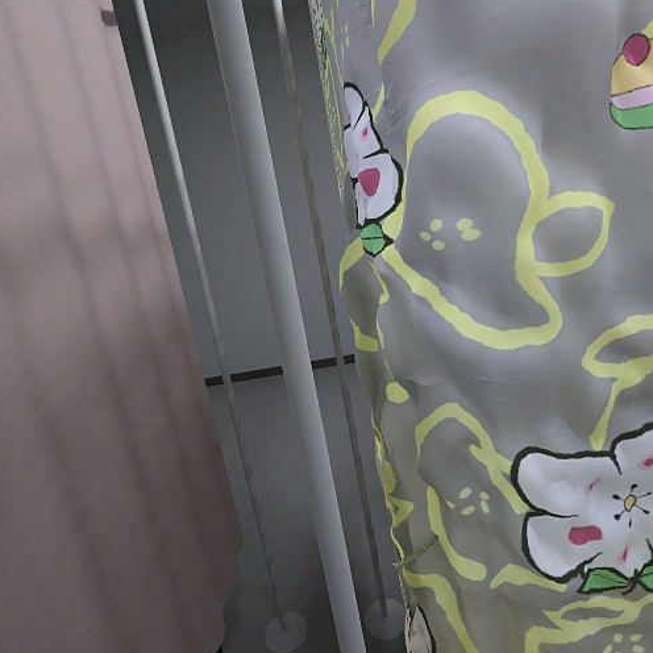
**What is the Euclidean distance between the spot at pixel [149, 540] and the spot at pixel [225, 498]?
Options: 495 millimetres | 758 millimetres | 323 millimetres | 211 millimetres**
495 millimetres

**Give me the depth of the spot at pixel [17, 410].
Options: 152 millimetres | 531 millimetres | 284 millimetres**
531 millimetres

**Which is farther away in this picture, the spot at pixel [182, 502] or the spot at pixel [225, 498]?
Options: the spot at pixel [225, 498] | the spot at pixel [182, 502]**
the spot at pixel [225, 498]

